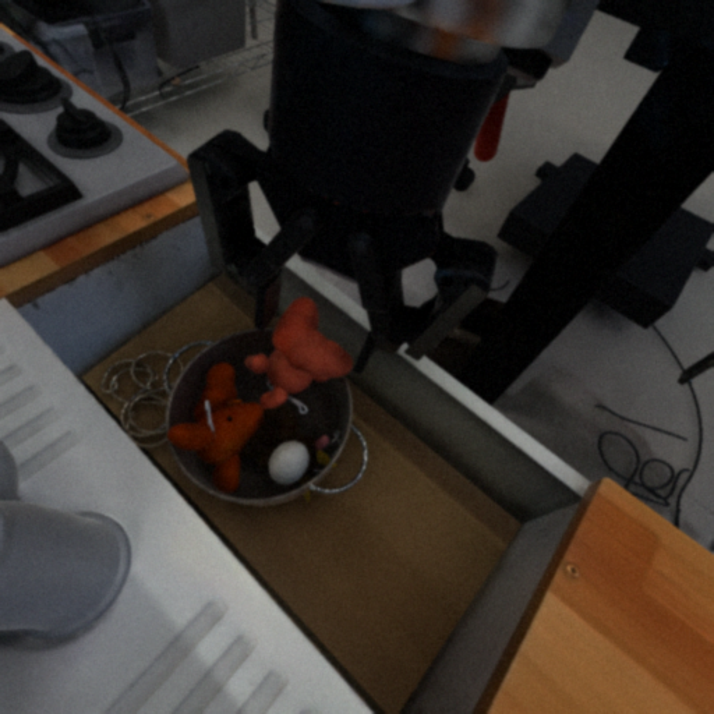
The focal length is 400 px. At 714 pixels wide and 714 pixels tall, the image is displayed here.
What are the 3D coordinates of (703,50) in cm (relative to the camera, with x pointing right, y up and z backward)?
(24.6, 21.7, -28.4)

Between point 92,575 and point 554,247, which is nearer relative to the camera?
point 92,575

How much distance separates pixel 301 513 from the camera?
289 millimetres

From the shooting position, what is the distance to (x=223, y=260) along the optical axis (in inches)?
8.17

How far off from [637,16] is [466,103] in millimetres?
226

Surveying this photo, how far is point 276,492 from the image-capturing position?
285 millimetres

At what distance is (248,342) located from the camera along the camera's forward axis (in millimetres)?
289

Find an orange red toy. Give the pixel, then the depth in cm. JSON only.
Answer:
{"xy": [215, 444], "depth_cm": 25.0}

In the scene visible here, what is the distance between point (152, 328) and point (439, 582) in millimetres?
300

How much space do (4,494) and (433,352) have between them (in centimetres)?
76.5

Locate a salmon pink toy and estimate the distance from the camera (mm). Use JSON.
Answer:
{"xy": [285, 370], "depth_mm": 257}

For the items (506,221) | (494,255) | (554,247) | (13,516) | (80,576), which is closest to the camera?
(13,516)

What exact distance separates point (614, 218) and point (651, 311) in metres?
0.725

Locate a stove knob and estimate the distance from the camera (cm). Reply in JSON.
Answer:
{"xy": [23, 87], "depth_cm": 30.5}

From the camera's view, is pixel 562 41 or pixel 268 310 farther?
pixel 268 310

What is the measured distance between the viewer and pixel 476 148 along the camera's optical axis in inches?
15.66

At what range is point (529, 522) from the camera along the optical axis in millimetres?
284

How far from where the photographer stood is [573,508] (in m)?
0.235

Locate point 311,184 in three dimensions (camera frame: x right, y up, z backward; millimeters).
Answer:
(-15, 58, -136)

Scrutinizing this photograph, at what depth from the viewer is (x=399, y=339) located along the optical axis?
0.714ft
